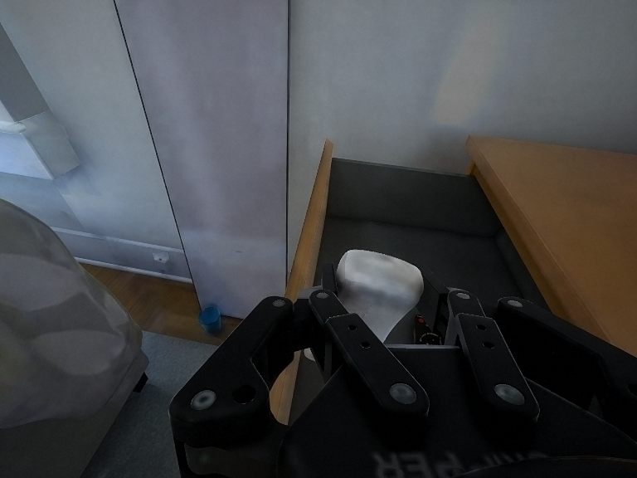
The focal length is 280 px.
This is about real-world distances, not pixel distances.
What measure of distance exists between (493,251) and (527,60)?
1.214 feet

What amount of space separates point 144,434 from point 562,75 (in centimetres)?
130.2

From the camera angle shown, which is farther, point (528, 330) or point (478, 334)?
point (528, 330)

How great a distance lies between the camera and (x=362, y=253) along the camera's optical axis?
14.8cm

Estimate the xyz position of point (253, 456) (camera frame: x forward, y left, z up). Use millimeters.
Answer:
(64, 15, -50)

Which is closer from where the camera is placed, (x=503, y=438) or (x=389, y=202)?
(x=503, y=438)

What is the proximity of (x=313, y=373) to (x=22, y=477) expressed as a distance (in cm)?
57.5

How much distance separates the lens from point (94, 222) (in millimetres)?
1074

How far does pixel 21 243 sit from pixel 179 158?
0.352 metres

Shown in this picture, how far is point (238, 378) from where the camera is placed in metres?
0.075

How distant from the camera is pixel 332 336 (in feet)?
0.303

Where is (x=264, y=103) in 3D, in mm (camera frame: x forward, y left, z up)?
(588, 115, 288)

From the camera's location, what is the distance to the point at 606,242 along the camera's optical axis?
1.039ft

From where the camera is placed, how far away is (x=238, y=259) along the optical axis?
2.882 feet

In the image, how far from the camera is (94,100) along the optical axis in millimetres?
727

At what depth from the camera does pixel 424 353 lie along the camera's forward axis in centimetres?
8.8

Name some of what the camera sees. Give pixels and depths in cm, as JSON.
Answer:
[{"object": "blue cup", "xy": [210, 319], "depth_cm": 104.8}]

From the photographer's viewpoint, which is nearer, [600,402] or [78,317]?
[600,402]
